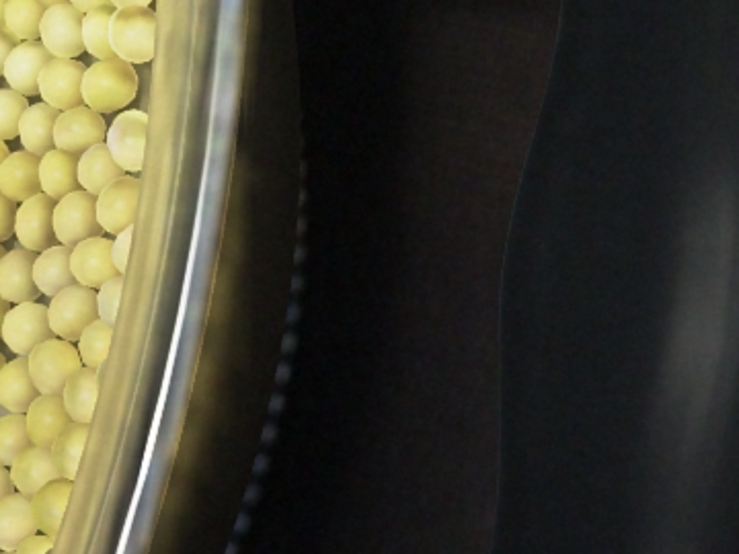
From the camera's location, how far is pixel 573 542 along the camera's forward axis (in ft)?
0.290

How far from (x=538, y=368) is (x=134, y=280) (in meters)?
0.033

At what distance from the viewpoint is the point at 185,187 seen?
9.8 cm

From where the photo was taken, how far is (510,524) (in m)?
0.093

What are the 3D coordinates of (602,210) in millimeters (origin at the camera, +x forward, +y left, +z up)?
(91, -15, 4)

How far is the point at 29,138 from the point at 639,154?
0.410 feet

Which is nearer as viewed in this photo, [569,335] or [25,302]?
[569,335]

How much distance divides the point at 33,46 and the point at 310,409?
0.066 meters

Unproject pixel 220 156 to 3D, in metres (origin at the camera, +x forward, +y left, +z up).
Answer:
(0.098, 0.010, 0.008)

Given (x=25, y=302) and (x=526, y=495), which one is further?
(x=25, y=302)

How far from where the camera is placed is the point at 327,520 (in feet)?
0.587

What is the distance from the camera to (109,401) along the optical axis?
10.7 cm

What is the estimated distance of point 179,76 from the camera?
108mm

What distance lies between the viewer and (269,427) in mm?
184

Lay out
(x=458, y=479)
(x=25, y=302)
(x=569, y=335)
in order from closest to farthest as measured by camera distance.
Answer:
(x=569, y=335) → (x=458, y=479) → (x=25, y=302)

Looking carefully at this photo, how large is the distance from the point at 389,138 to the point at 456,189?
0.012 metres

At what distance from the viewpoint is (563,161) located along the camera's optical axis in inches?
3.70

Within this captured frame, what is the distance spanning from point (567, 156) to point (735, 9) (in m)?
0.014

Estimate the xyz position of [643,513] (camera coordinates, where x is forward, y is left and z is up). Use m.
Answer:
(0.086, -0.016, -0.014)

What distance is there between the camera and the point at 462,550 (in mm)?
172

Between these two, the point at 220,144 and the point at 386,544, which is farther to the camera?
the point at 386,544

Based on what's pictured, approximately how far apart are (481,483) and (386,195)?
0.038 m

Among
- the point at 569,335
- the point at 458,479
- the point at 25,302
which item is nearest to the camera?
the point at 569,335
